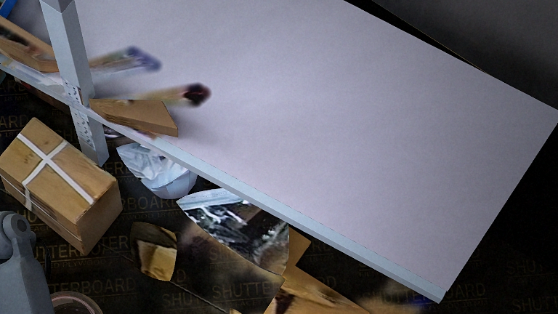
What's the distance to the brown cardboard at column 152, row 110 from the camera position? ~9.2ft.
does the surface at column 516, row 6 exceed 7ft in distance from the camera
(Y/N) Y.
Distance, the surface at column 410, row 13 to the brown cardboard at column 152, row 110? ~2.8ft.
Is the gap between the camera and the cardboard scrap at column 155, row 240 smaller than 20ft? (Y/N) Y.
Distance of the surface at column 38, row 126 from the lens? ~10.1ft.
What depth does the camera see the strapped brown parcel at column 31, row 166 at? ~10.0ft.
How far would I have to move to get from the cardboard scrap at column 155, row 240 to the strapped brown parcel at column 31, row 166 in a straight line? ~1.2ft.
Tell me the distance from the viewpoint to the surface at column 204, row 211. ~10.3ft.
